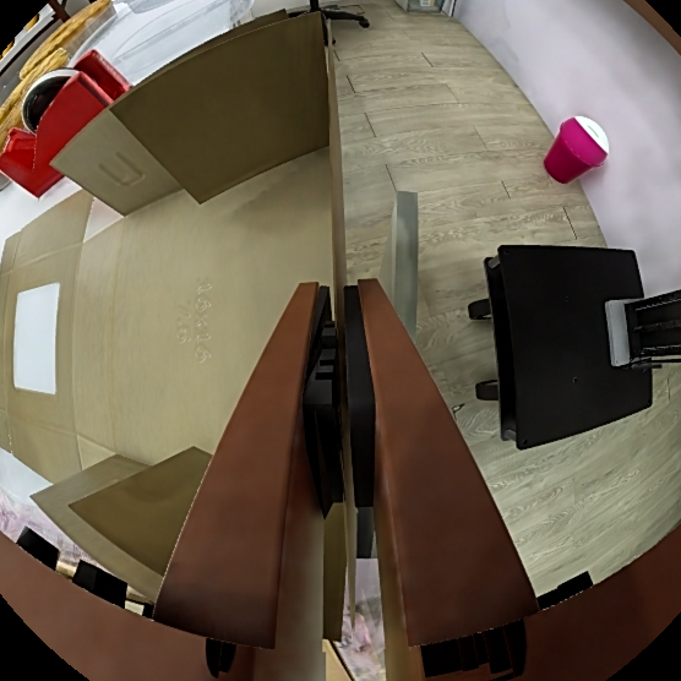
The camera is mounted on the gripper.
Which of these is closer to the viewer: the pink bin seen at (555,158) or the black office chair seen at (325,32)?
The pink bin.
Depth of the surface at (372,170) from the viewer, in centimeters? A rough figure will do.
Around 103 cm.
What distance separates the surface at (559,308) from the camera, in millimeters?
Around 578 mm.
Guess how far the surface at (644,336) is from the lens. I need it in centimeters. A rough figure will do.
Around 48 cm.
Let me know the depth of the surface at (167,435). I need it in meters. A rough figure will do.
Around 0.14 m.
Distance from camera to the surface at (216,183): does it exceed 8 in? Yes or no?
No.
